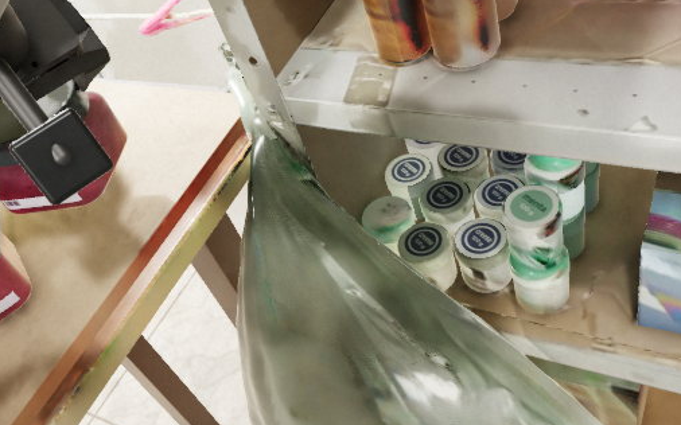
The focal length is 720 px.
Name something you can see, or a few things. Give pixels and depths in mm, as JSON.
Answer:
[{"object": "pink clothes peg", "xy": [148, 26], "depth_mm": 709}, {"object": "jar", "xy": [541, 227], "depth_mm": 649}, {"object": "carton", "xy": [676, 214], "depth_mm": 619}]

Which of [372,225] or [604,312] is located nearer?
[604,312]

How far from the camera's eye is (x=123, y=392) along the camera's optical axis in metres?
1.67

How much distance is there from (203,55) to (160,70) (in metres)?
0.14

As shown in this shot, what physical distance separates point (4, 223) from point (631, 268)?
601mm

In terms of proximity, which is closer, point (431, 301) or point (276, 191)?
point (276, 191)

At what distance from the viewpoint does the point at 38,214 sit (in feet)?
2.00

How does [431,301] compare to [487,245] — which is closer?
[431,301]

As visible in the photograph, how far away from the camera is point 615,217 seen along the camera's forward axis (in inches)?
30.82

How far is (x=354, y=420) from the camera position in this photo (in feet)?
2.25

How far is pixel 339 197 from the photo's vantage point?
75.7cm

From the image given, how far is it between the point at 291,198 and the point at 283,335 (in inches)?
5.04

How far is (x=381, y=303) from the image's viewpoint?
0.65 metres

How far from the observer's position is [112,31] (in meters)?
1.37

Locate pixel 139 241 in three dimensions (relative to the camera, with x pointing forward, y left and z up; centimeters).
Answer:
(55.2, 15.5, -2.2)

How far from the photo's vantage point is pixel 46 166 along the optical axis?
1.318 feet

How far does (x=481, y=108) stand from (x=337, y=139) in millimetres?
234

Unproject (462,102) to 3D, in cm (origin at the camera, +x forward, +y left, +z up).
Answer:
(53.4, -9.1, 8.2)
